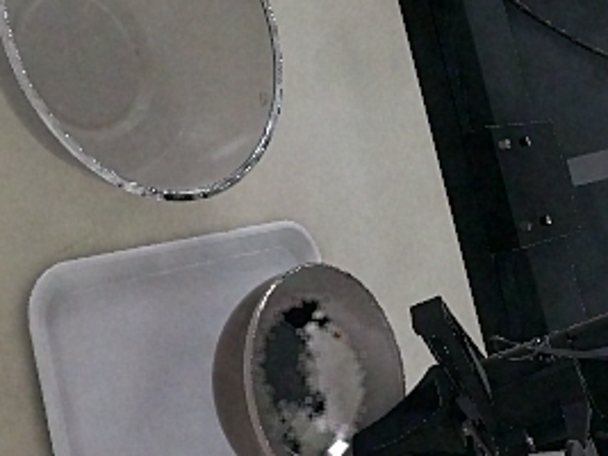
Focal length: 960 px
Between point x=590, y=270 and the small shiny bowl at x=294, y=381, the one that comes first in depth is the small shiny bowl at x=294, y=381.
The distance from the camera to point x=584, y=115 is 1.158 m.
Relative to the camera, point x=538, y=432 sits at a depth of 0.551 m.
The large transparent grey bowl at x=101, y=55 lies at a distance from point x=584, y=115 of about 0.707 m.
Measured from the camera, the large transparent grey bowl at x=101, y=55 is 0.622 m away.
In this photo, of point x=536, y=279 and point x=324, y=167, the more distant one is point x=536, y=279.
